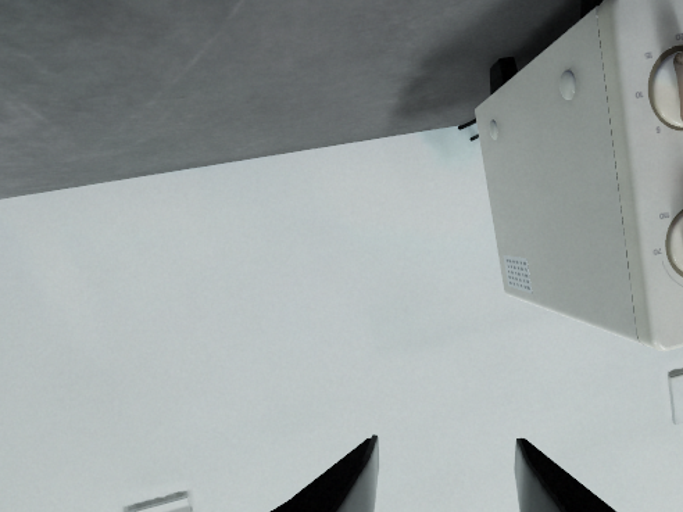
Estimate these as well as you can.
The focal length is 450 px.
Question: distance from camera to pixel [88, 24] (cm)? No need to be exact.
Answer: 23 cm.

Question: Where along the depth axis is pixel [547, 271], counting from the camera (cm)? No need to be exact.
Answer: 30 cm.

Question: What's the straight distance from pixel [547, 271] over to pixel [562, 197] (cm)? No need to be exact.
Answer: 6 cm.

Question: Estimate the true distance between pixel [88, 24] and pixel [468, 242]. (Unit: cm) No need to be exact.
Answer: 52 cm.

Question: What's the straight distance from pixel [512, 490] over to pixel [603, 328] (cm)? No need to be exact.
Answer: 55 cm.

